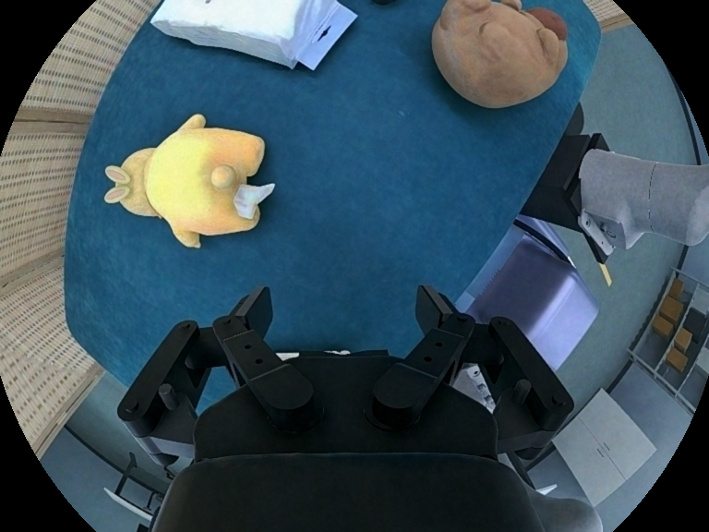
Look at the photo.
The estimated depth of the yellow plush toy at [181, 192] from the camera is 7.9 inches.
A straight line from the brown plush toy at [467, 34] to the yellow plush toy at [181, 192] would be 12.7 inches long.
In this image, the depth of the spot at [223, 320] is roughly 3.8 inches.
